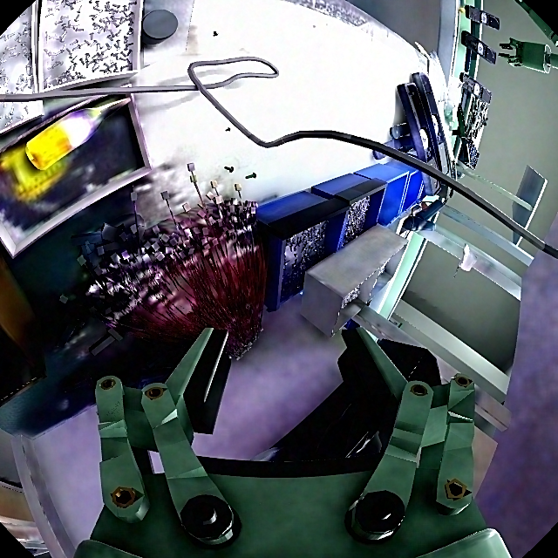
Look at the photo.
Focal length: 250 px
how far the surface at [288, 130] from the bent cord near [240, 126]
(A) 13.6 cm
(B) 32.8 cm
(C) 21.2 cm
(A) 13.6 cm
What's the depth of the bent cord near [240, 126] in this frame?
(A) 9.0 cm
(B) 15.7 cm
(B) 15.7 cm
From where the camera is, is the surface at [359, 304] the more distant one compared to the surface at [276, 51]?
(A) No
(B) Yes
(B) Yes
